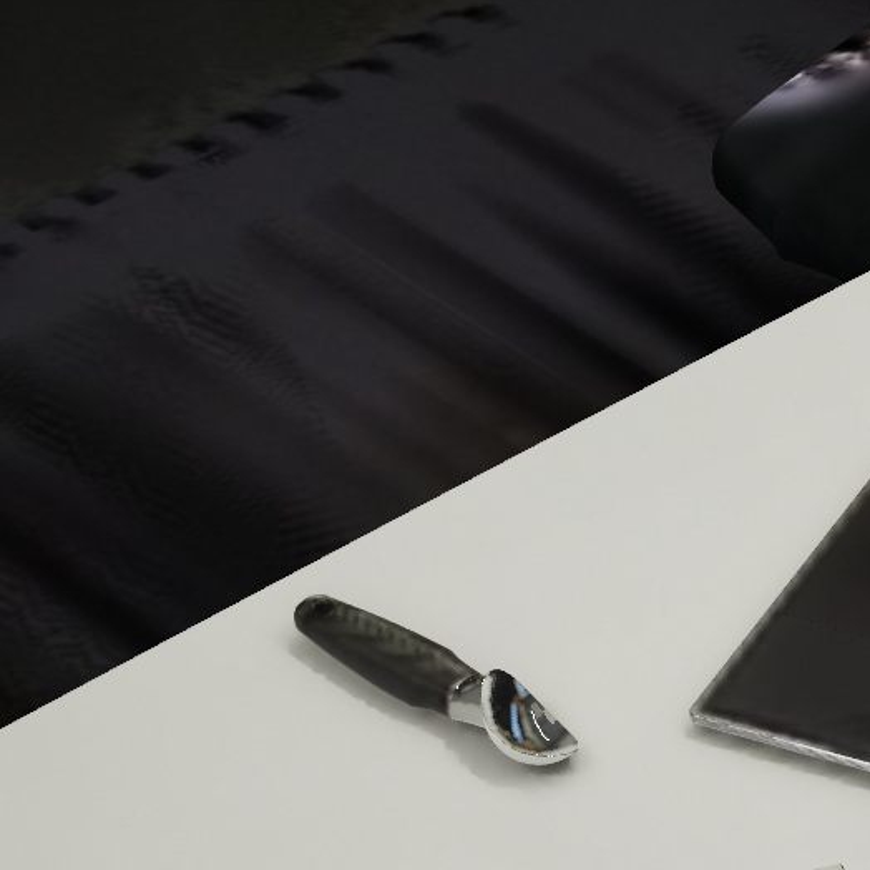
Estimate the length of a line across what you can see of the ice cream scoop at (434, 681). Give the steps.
Physical size ≈ 3.4 cm
Edge pixels: (421, 708), (451, 650)
Size in pixels = sqrt((451 - 421)^2 + (708 - 650)^2) = 65 px
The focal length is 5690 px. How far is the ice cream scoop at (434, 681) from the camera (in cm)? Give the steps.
Depth = focal length * physical size / size in pixels = 5690 * 3.4 / 65 = 297.6 cm
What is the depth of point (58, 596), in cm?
424.3
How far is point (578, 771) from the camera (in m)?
2.852
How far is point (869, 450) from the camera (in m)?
3.090
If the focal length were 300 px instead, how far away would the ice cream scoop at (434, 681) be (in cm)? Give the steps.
Depth = focal length * physical size / size in pixels = 300 * 3.4 / 65 = 15.7 cm
